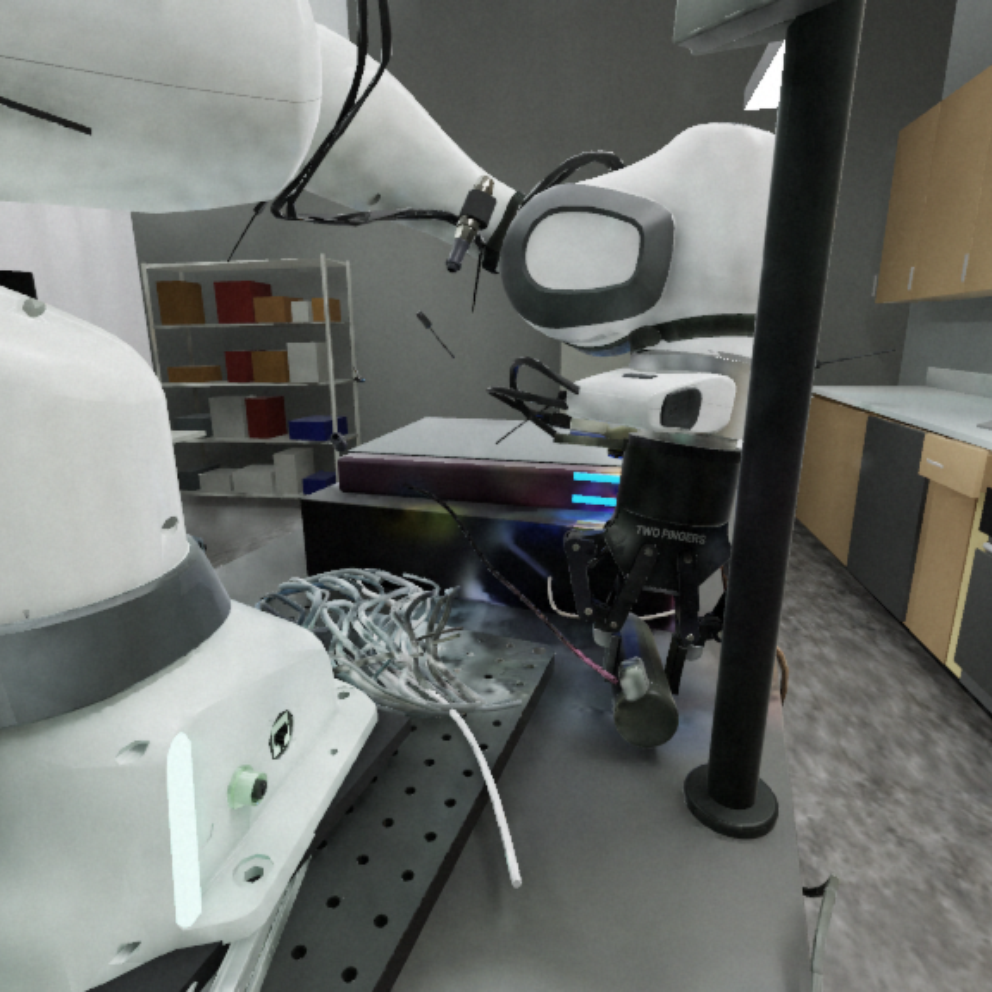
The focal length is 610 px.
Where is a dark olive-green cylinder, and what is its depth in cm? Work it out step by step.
Pixel: (650, 686)
Edges: (611, 690), (664, 673)
Size in the image = sqrt((664 - 611)**2 + (690 - 673)**2) = 56 px
Physical size ~ 3.9 cm
Depth = focal length * physical size / size in the image = 610 * 3.9 / 56 = 42.5 cm
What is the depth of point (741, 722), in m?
0.33
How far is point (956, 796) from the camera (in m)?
1.67
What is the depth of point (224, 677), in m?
0.26
